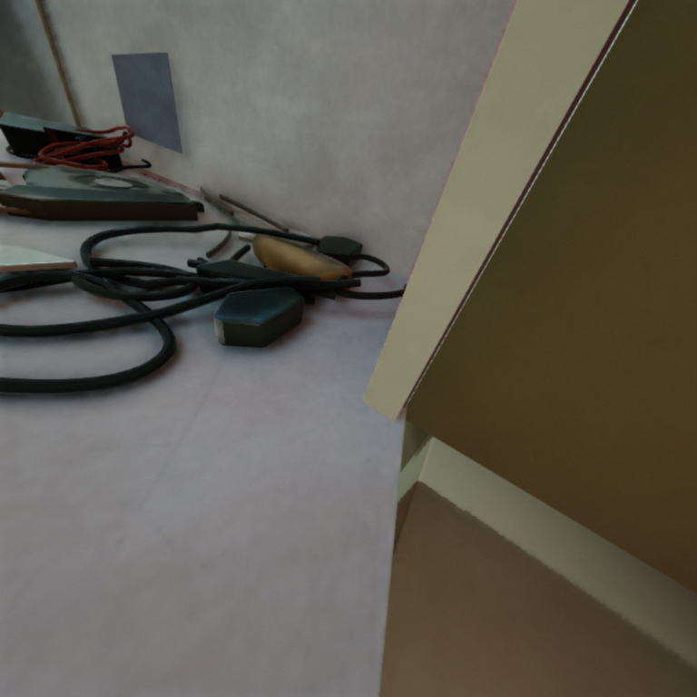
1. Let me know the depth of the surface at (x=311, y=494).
About 7 cm
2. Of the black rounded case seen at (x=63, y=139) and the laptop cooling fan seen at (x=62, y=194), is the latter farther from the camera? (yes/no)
No
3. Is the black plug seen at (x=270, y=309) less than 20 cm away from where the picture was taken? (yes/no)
Yes
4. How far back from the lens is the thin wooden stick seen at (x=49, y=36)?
About 30 cm
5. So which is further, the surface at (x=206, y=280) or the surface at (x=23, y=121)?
The surface at (x=23, y=121)
